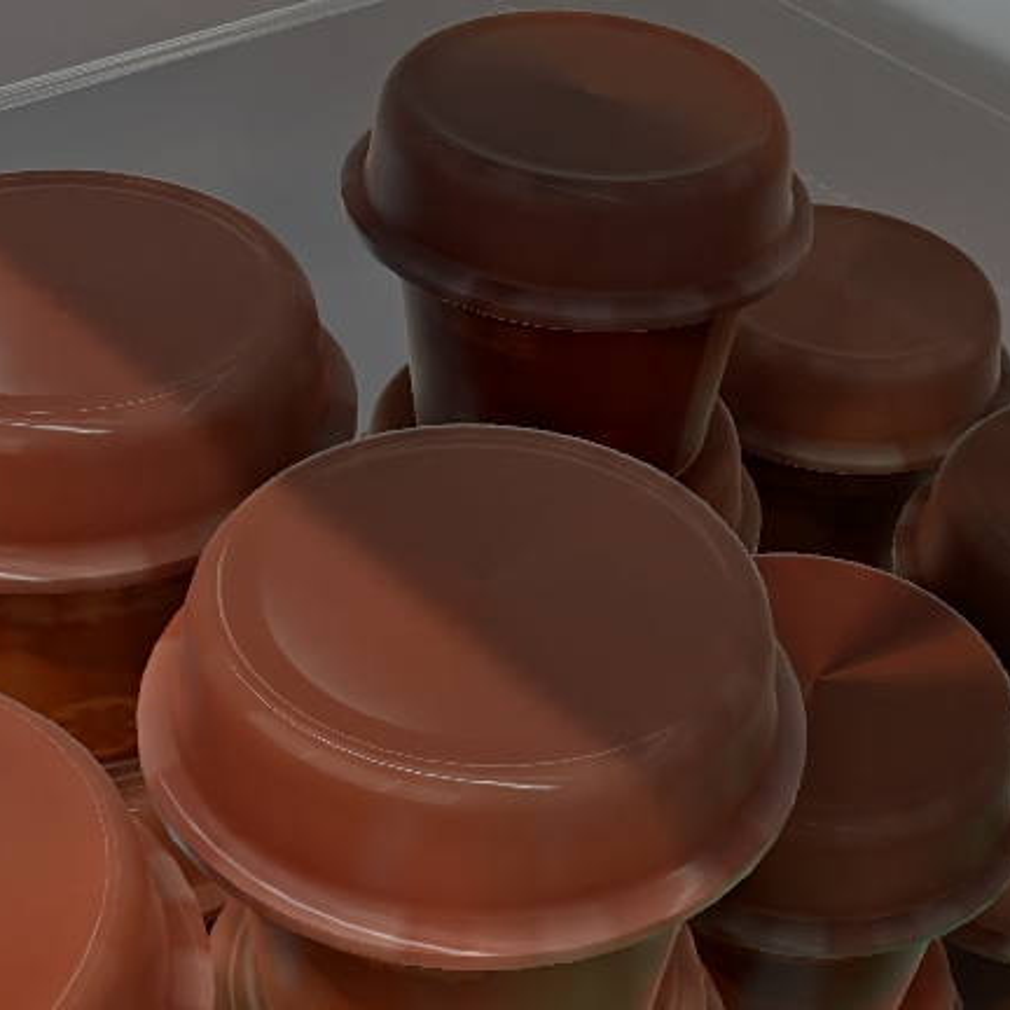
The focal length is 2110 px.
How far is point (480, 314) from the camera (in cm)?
25.5
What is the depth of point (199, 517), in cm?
20.5
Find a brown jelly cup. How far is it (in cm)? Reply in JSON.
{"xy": [499, 604], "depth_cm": 18.2}
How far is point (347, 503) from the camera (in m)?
0.191
